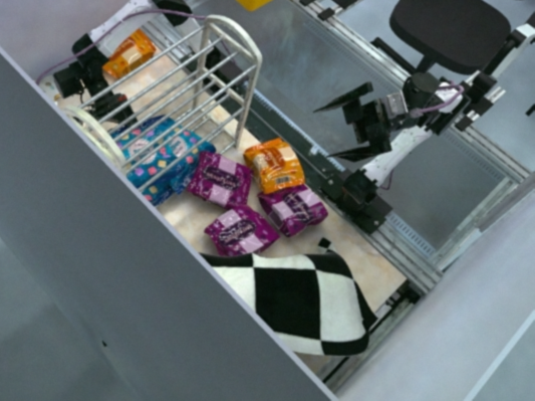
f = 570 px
Quick check: width of the orange candy bag at (x=278, y=168)? Tell me briefly.
0.13 meters
How far is the purple candy bag at (x=245, y=221) from the orange candy bag at (x=278, y=168)? Tell me briefly.
roughly 0.19 meters
Quick one: depth of the orange candy bag at (x=278, y=168)? Tell me briefly.
Depth: 1.59 meters.
